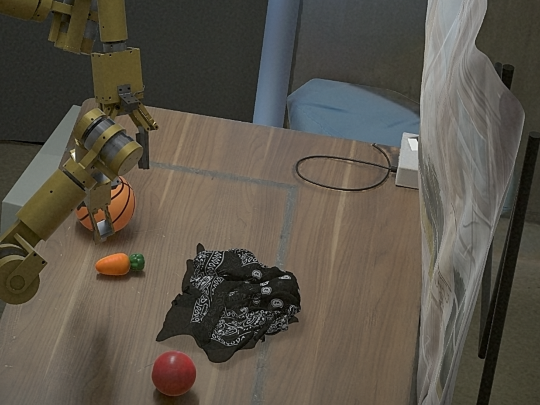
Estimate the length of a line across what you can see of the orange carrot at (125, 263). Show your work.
True size ≈ 9.1 cm
Opposite edges: (95, 264), (144, 263)
Apparent size = √((144 - 95)² + (264 - 263)²) = 49 px
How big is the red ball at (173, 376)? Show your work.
True size ≈ 7.8 cm
Opposite edges: (173, 350), (173, 396)
Apparent size = 396 - 350 = 46 px
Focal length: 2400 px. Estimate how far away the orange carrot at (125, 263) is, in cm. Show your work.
Depth = focal length · true size / apparent size = 2400 · 9.1 / 49 = 445.7 cm
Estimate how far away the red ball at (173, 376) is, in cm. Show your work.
Depth = focal length · true size / apparent size = 2400 · 7.8 / 46 = 407.0 cm
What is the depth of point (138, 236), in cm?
454.9
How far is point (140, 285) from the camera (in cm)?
441.5
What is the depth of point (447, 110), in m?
3.826
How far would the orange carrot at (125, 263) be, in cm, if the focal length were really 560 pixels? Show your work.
Depth = focal length · true size / apparent size = 560 · 9.1 / 49 = 104.0 cm
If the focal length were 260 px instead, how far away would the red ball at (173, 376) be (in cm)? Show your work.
Depth = focal length · true size / apparent size = 260 · 7.8 / 46 = 44.1 cm
